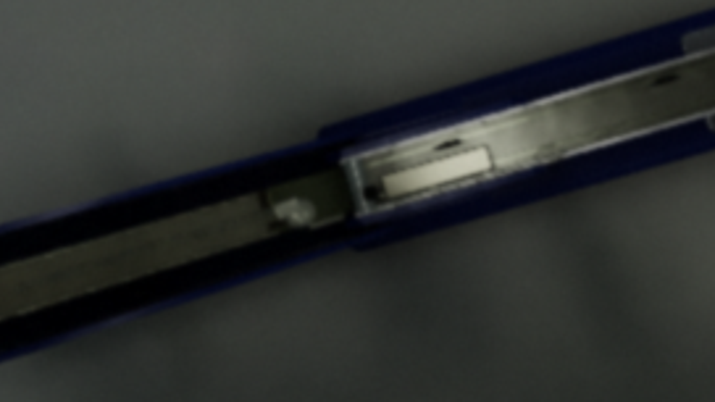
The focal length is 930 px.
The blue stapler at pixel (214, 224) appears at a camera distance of 22 centimetres.
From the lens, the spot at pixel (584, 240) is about 26 centimetres away.
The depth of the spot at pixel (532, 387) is 26 centimetres.
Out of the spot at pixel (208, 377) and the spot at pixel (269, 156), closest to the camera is the spot at pixel (269, 156).
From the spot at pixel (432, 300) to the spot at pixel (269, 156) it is 7 centimetres.
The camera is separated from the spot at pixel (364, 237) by 23 centimetres.
